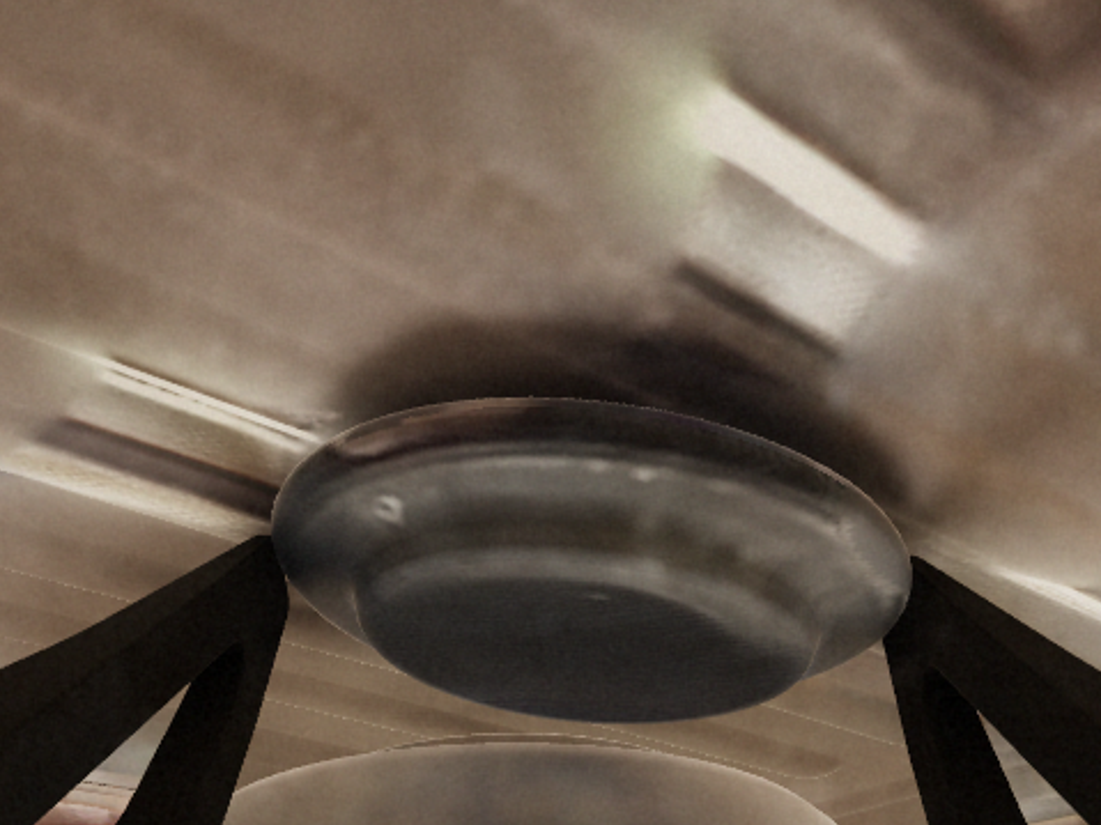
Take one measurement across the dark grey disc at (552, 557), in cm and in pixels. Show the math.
Physical span ≈ 8.3 cm
Endpoints: (271, 526), (907, 597)
Apparent span = √((907 − 271)² + (597 − 526)²) = 640 px
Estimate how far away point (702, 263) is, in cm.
8.0
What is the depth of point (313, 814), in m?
0.130
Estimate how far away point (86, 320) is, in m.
0.087
